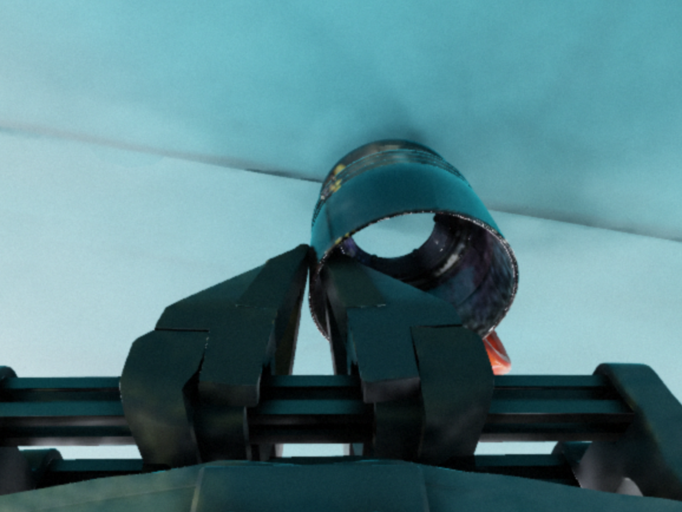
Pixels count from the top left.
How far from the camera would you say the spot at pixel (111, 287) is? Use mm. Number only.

252

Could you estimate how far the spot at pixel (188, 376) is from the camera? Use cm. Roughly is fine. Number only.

8

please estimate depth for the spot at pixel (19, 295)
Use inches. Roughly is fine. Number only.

10

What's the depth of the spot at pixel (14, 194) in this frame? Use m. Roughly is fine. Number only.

0.21

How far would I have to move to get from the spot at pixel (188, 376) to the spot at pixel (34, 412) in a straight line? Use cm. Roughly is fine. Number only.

3

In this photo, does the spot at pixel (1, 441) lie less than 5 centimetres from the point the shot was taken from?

No.

